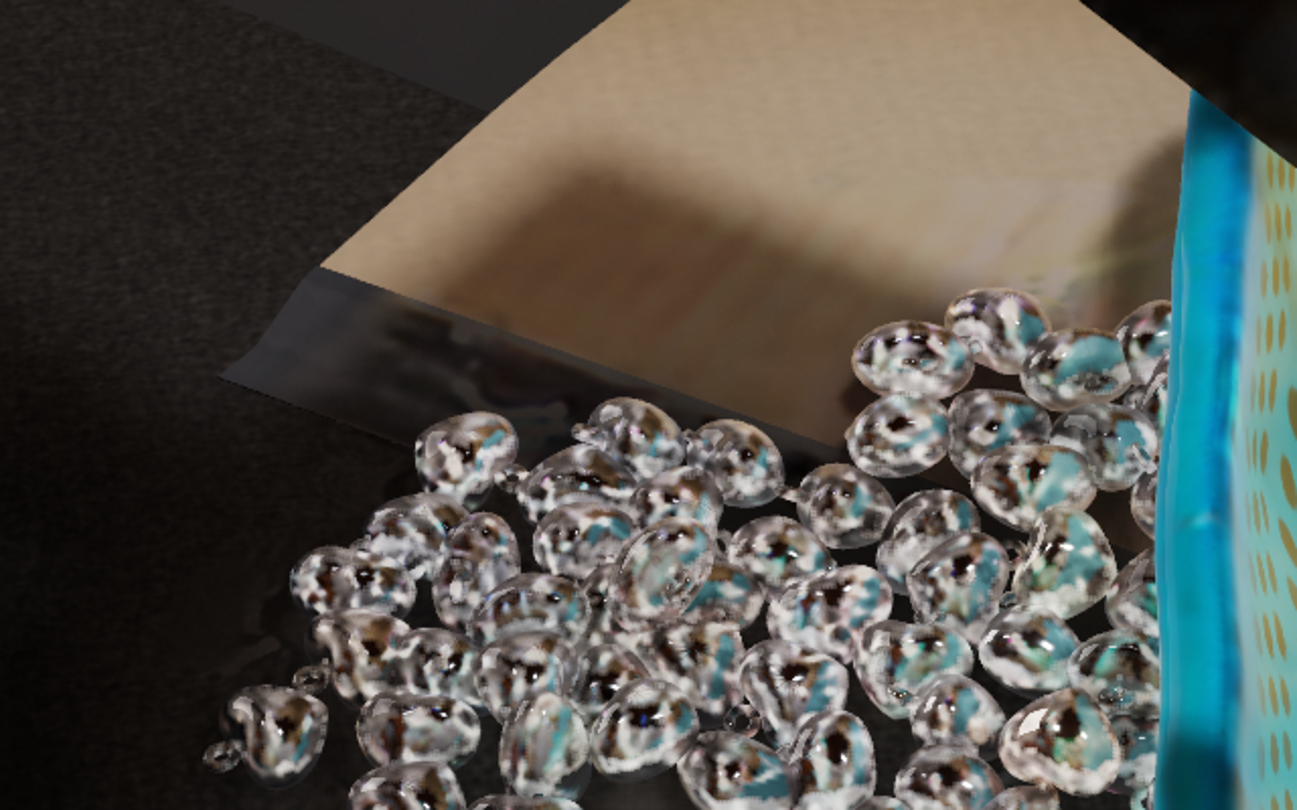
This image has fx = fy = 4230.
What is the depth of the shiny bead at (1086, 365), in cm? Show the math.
True size ≈ 1.6 cm
Edge pixels: (1021, 378), (1124, 358)
Apparent size = sqrt((1124 - 1021)^2 + (378 - 358)^2) = 105 px
Depth = focal length * true size / apparent size = 4230 * 1.6 / 105 = 64.5 cm
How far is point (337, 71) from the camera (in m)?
0.72
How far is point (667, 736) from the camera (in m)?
0.57
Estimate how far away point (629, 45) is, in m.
0.71
